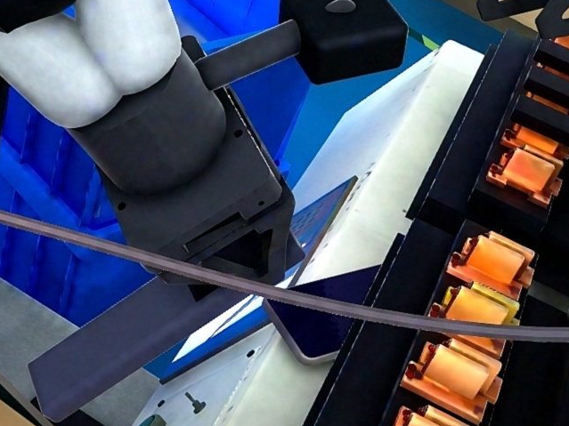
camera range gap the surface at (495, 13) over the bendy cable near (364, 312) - 38cm.
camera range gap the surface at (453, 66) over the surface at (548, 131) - 32cm.
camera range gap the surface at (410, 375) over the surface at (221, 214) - 29cm.
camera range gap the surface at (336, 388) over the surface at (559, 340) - 41cm.
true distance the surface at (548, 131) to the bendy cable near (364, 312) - 69cm.
